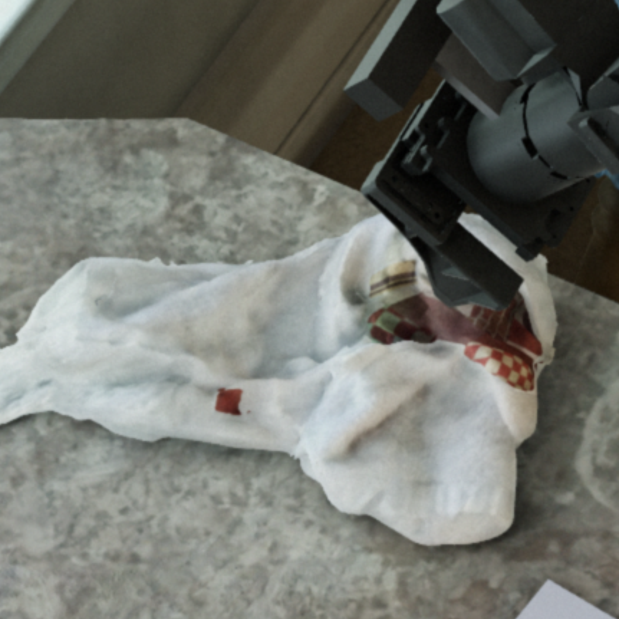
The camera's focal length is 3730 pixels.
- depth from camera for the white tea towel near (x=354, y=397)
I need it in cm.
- 209cm
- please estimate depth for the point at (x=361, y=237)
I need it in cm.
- 211cm
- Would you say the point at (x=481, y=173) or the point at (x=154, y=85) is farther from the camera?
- The point at (x=154, y=85)
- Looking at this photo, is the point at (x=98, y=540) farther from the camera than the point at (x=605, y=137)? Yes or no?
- Yes
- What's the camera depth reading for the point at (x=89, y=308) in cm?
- 211cm
